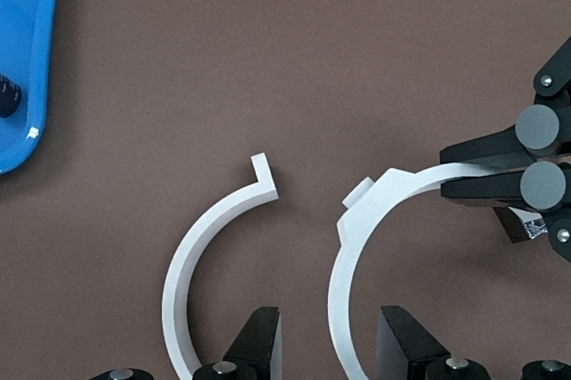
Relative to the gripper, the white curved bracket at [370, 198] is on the right.
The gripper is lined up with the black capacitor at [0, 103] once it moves 247 millimeters to the left and 110 millimeters up.
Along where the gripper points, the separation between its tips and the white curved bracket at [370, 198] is 46 millimeters.
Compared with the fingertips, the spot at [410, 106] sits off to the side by 67 millimeters to the right.
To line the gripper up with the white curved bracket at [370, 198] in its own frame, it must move 40 millimeters up.
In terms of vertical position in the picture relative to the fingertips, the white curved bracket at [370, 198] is further up.
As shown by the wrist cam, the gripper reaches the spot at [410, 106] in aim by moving up.
